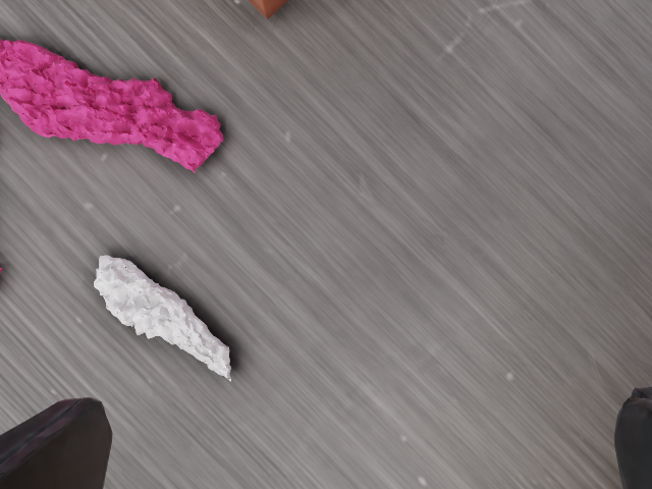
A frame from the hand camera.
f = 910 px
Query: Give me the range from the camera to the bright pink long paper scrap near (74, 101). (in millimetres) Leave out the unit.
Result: 425
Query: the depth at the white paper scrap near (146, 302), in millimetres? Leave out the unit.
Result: 422
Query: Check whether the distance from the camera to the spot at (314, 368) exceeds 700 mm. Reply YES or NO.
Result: NO
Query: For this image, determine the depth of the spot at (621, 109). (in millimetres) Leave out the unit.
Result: 434
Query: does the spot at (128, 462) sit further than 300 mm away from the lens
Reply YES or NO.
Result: YES
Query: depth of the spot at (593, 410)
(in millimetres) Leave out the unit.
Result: 427
